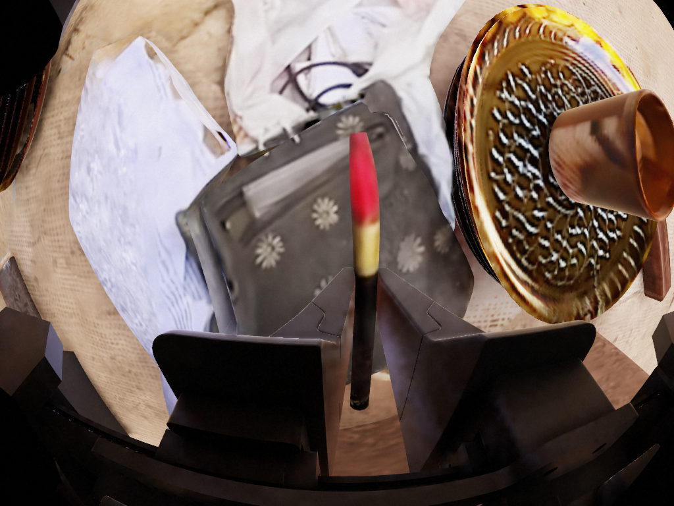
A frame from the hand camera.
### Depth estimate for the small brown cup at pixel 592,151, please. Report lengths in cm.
From where the picture was taken, the small brown cup at pixel 592,151 is about 8.9 centimetres away.

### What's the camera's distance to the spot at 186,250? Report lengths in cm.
In this image, the depth of the spot at 186,250 is roughly 13.5 centimetres.

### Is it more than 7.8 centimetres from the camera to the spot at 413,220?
Yes.

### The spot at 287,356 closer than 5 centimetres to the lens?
Yes.

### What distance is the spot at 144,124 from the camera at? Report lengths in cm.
The z-distance from the camera to the spot at 144,124 is 12.2 centimetres.

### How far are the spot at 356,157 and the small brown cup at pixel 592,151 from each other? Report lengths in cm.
The 3D distance between the spot at 356,157 and the small brown cup at pixel 592,151 comes to 11.4 centimetres.

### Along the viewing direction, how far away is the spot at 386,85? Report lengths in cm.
The distance between the lens and the spot at 386,85 is 12.1 centimetres.

